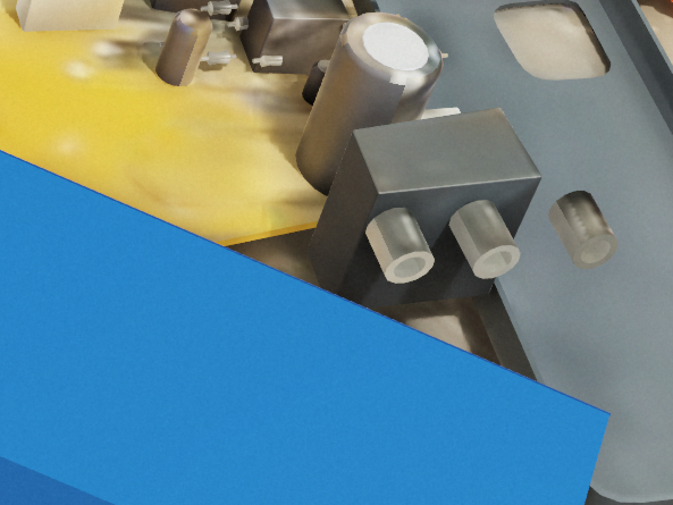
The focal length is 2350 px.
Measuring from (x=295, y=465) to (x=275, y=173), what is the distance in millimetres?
100

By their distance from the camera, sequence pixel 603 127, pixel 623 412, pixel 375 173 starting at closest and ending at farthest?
pixel 375 173 < pixel 623 412 < pixel 603 127

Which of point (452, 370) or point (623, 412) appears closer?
point (452, 370)

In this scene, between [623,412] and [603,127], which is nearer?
[623,412]

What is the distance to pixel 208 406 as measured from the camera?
0.305 m

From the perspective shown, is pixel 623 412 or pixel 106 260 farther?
pixel 623 412

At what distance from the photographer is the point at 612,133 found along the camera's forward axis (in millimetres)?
437

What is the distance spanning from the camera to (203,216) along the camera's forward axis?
0.381m

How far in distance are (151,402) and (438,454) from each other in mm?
39

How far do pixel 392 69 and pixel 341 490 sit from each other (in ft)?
0.313

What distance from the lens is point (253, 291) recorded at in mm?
322

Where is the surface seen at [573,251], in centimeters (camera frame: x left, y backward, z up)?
(-3.7, -37.0, 0.0)

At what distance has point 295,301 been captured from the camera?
322mm

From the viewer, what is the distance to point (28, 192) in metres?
0.322

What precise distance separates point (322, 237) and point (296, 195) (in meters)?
0.017

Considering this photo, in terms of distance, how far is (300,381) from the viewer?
0.312 meters

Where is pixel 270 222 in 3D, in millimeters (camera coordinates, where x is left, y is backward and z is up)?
(11, -385, 5)

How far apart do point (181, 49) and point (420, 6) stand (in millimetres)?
68

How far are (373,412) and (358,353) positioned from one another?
0.034ft

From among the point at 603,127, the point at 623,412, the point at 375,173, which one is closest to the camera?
the point at 375,173

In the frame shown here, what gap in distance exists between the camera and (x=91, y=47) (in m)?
0.402

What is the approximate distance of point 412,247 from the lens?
1.164ft

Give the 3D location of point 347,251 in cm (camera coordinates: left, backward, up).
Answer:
(-0.2, -36.7, 0.0)
